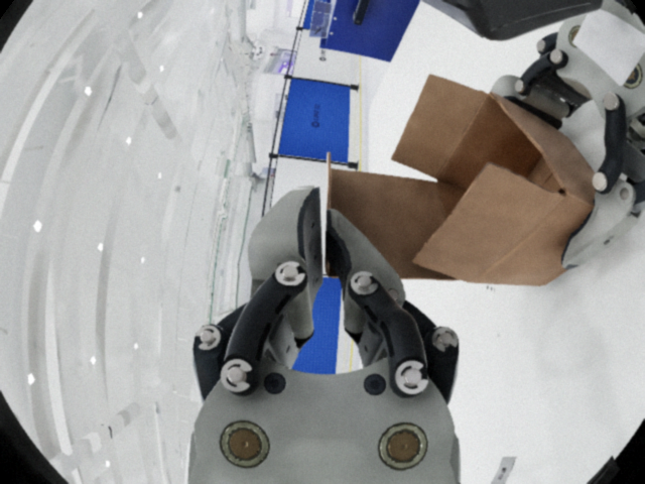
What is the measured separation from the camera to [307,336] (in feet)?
0.352

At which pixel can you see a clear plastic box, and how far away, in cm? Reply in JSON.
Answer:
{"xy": [325, 12], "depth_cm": 48.7}

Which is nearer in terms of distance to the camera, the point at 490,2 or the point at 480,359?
the point at 490,2

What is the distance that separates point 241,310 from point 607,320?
19.4 cm

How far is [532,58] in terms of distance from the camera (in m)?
0.142

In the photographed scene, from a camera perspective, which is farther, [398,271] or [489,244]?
[398,271]

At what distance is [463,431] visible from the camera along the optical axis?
0.192 m

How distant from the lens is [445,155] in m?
0.159

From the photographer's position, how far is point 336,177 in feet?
0.548

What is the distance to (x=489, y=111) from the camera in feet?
0.410

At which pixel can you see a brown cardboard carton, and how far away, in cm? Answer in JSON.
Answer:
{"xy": [494, 204], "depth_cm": 8.9}

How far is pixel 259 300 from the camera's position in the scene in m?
0.071

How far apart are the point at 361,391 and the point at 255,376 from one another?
27 mm

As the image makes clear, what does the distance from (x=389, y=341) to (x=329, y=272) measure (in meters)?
0.066

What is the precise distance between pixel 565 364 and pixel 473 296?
0.399 ft

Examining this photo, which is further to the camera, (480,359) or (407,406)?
(480,359)

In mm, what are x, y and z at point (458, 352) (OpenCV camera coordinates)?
(43, 35, 73)

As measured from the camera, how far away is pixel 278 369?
6.4 centimetres

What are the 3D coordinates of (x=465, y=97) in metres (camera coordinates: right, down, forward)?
(0.081, -0.082, 0.123)
